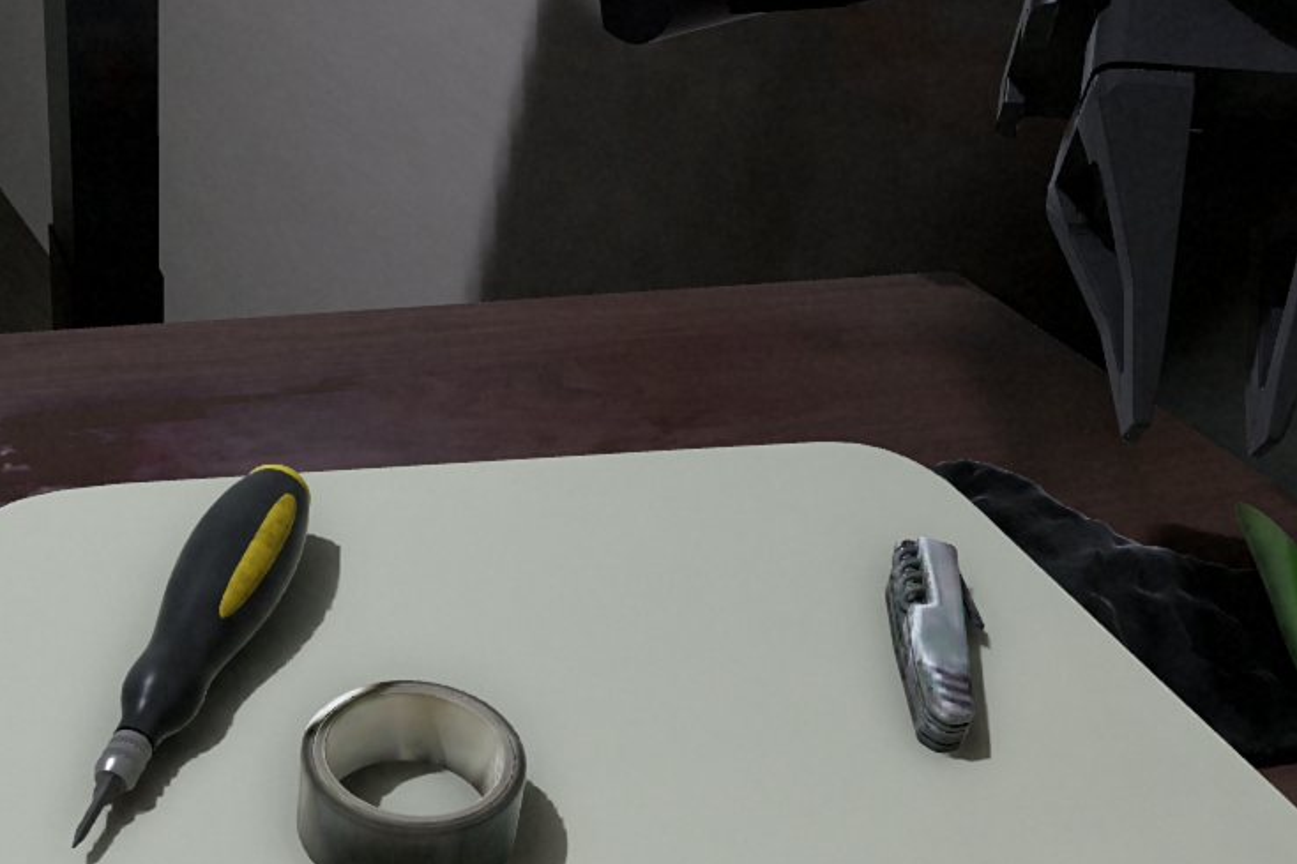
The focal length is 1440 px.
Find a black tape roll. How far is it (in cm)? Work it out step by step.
Pixel: (345, 737)
Edge pixels: (298, 783), (521, 801)
Size in pixels = √((521 − 298)² + (801 − 783)²) = 224 px
Actual size ≈ 3.8 cm
Distance from the camera = focal length × actual size ÷ size in pixels = 1440 × 3.8 ÷ 224 = 24.4 cm
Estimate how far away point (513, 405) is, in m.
0.479
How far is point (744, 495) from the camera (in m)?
0.377
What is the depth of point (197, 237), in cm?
161.7
